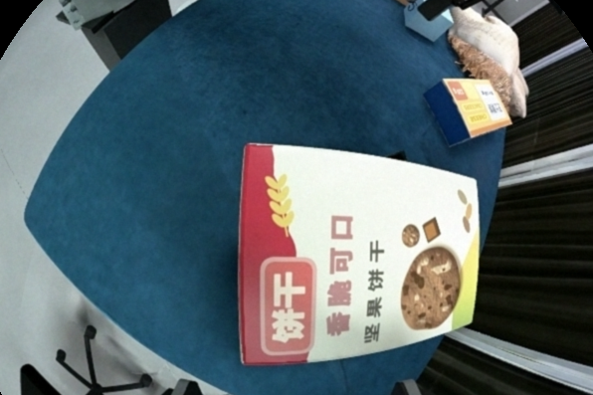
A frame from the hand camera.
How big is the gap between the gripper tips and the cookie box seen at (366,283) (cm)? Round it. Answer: 6 centimetres.
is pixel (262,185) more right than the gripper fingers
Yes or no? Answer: No.
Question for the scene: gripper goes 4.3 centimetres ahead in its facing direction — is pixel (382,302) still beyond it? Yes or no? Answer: No.
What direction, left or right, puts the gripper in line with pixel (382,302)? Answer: Right.
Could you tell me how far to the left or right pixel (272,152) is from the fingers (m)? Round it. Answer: 0.01 metres to the left.
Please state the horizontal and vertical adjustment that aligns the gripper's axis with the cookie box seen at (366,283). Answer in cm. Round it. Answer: 3 centimetres to the right, 4 centimetres up.
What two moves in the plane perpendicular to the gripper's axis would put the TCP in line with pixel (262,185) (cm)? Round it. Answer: 1 centimetre to the left, 8 centimetres up.
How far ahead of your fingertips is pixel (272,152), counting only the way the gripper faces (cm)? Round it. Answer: 4 centimetres.
